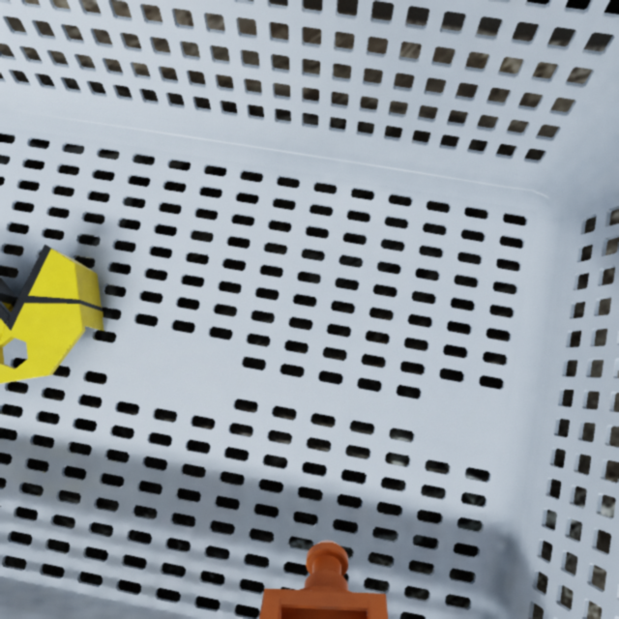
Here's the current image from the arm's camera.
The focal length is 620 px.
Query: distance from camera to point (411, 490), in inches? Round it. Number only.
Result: 9
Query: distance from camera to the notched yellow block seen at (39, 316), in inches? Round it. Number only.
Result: 9
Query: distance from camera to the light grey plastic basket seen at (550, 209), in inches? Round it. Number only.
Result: 10
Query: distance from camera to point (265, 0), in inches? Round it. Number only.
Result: 7
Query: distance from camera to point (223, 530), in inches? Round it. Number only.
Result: 9
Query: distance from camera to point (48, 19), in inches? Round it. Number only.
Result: 8
